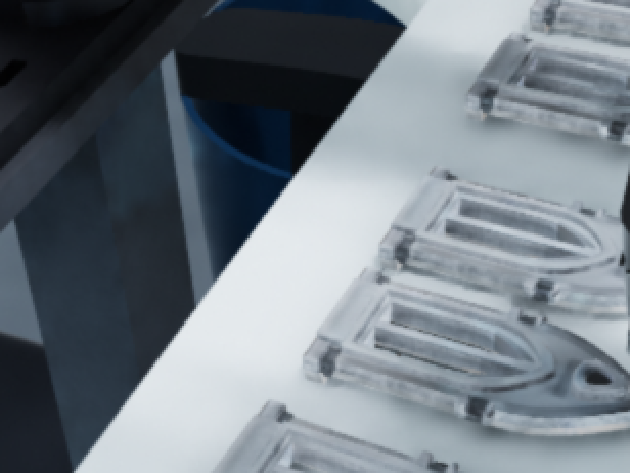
- the spot at pixel (410, 332) camera depth: 383 mm
- range offset the spot at pixel (33, 271) behind the spot at pixel (438, 293): 179 mm
- measured depth of the spot at pixel (74, 48): 470 mm
- farther item, the spot at pixel (166, 175) vs the spot at pixel (86, 33): the spot at pixel (166, 175)
- depth of the spot at pixel (95, 377): 595 mm
